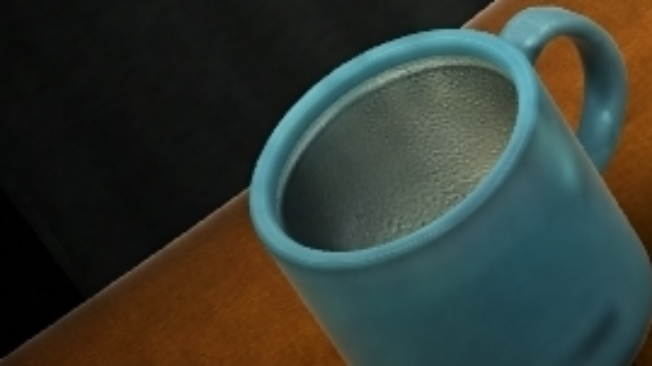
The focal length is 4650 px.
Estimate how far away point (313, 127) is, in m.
1.224
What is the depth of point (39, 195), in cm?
216.4
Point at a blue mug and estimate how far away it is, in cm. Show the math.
Position in the image: (447, 226)
Endpoints: (254, 229), (605, 183)
Size in the image = sqrt((605 - 254)**2 + (229 - 183)**2) = 354 px
Actual size ~ 9.2 cm
Distance = focal length * actual size / size in the image = 4650 * 9.2 / 354 = 120.8 cm
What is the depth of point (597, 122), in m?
1.244
